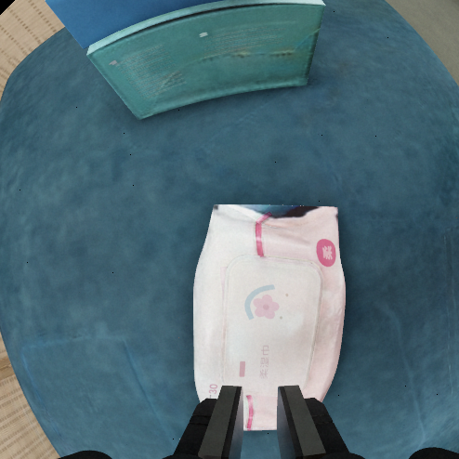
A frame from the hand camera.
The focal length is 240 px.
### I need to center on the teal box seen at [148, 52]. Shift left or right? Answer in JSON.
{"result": "left"}

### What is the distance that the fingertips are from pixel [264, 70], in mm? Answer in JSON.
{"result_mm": 225}

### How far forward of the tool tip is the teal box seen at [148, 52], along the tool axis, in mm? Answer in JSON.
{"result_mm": 39}

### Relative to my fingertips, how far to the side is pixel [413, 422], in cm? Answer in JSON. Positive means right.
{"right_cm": 16.4}

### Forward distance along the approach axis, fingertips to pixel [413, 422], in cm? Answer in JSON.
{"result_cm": 11.0}

